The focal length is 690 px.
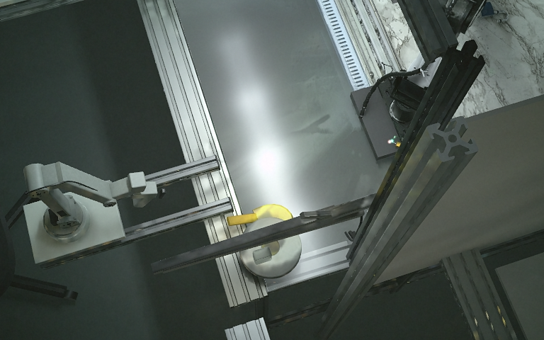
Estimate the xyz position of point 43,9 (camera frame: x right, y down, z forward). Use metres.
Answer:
(-0.593, -0.417, 1.793)

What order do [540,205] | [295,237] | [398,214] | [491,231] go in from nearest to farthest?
[398,214], [540,205], [491,231], [295,237]

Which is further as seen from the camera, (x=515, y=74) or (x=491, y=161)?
(x=515, y=74)

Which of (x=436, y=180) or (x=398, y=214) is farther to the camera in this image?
(x=398, y=214)

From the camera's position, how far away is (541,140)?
0.880 m

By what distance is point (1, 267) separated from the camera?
1848 mm

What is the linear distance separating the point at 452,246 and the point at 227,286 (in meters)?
0.503

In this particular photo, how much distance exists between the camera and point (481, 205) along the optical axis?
1.148 m

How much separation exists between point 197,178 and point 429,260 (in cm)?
57.1

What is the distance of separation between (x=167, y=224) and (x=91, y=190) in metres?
0.261

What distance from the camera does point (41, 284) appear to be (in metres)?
2.210

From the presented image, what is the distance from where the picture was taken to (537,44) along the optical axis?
177.9 centimetres

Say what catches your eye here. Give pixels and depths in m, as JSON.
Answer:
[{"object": "blue padlock", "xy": [486, 8], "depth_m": 1.797}]

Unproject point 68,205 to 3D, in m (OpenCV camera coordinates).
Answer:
(-0.425, 0.073, 1.442)

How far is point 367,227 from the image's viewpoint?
4.316ft

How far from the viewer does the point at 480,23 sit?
180.0cm

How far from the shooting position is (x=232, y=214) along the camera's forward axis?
5.300 feet

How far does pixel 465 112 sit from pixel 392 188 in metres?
0.746
